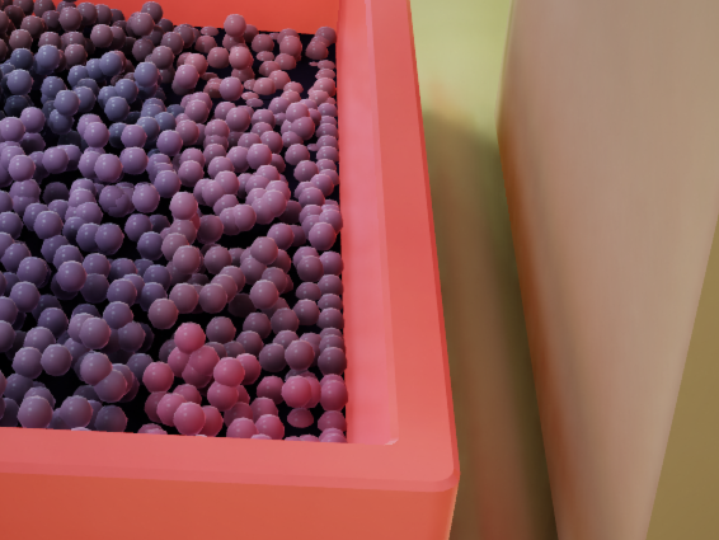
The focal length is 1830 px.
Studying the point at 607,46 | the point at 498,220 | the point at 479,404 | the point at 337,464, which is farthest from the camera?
the point at 498,220

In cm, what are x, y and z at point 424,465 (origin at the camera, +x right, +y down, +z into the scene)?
(0.9, 2.6, 24.5)

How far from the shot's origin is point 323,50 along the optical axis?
0.439 m

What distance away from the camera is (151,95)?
407 millimetres

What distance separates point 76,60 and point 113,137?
0.120ft

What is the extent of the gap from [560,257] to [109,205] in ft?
0.292

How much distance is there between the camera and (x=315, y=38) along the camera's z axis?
0.445 metres

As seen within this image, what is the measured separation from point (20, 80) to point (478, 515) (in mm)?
137

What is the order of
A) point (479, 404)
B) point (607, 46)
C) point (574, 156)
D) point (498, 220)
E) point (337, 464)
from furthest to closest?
point (498, 220) → point (479, 404) → point (574, 156) → point (607, 46) → point (337, 464)

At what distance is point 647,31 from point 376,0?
0.320 ft

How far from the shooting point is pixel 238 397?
0.321m

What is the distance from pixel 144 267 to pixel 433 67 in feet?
0.491

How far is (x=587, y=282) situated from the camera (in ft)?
1.028

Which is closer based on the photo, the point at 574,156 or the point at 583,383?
the point at 583,383

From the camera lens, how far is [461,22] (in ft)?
1.638

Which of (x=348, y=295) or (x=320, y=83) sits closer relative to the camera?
(x=348, y=295)

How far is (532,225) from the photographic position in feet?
1.247

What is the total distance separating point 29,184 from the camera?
0.358 metres

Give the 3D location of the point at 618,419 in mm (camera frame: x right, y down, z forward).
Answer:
(40, 23, 280)

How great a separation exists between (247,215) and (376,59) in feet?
0.144

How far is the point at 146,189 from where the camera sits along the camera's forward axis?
1.166 feet

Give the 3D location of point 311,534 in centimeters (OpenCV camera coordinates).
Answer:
(-0.6, 3.6, 24.6)

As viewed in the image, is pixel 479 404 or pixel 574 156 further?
pixel 479 404
